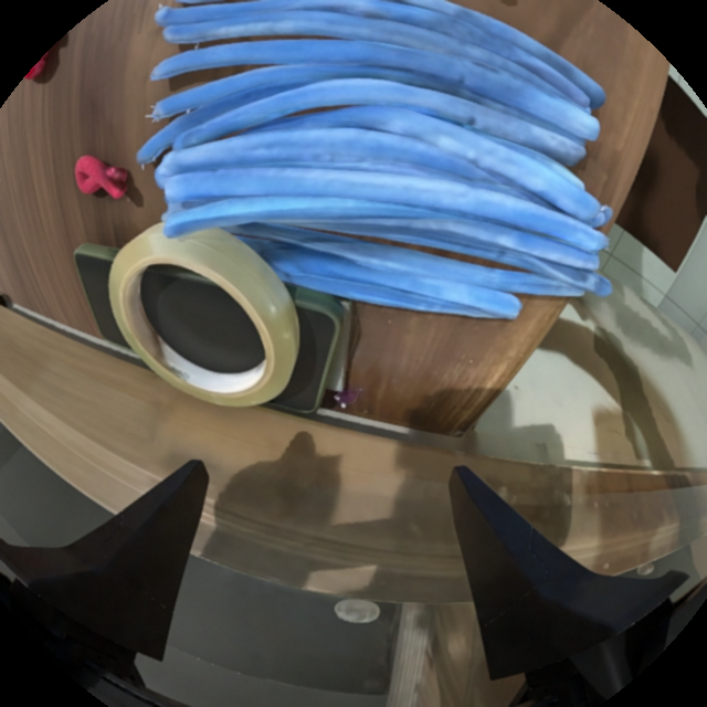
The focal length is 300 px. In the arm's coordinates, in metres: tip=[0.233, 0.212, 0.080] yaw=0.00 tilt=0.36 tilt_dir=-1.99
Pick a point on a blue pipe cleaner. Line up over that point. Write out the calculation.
Blue pipe cleaner: pixel (462, 49)
Where the gripper would land: (355, 340)
Offset right in the image ≈ 0.032 m
Offset up in the image ≈ 0.124 m
Image right, in the arm's axes = (cos(yaw), sin(yaw)) = (cos(0.00), sin(0.00)) = (1.000, 0.000)
Image up, in the arm's axes = (-sin(yaw), cos(yaw)) = (0.000, 1.000)
Move = offset right × image right + offset up × image up = 0.032 × (1.000, 0.000) + 0.124 × (0.000, 1.000) = (0.032, 0.124) m
Goal = tip + move = (0.233, 0.212) + (0.032, 0.124) = (0.265, 0.336) m
Distance to move = √(0.032² + 0.124²) = 0.128 m
Lined up before moving (within 0.02 m)? 0.128 ≥ 0.02, so no
